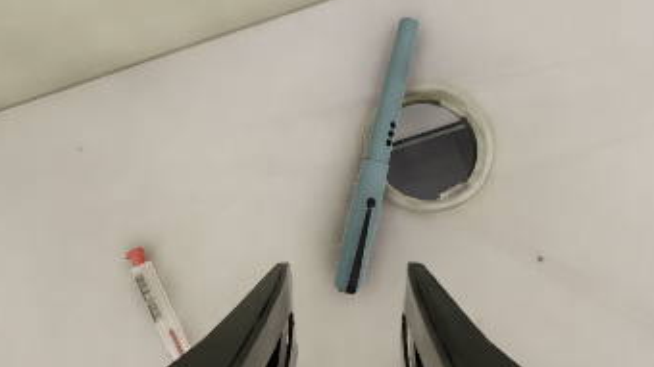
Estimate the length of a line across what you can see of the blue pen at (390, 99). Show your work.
True size ≈ 7.5 cm
Opposite edges: (376, 159), (411, 19)
Apparent size = √((411 − 376)² + (159 − 19)²) = 144 px
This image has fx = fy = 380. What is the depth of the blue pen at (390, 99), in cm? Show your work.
Depth = focal length × true size ÷ apparent size = 380 × 7.5 ÷ 144 = 19.8 cm
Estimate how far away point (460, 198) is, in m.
0.193
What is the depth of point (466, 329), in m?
0.066
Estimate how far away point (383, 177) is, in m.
0.185
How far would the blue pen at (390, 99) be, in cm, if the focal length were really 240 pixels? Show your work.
Depth = focal length × true size ÷ apparent size = 240 × 7.5 ÷ 144 = 12.5 cm
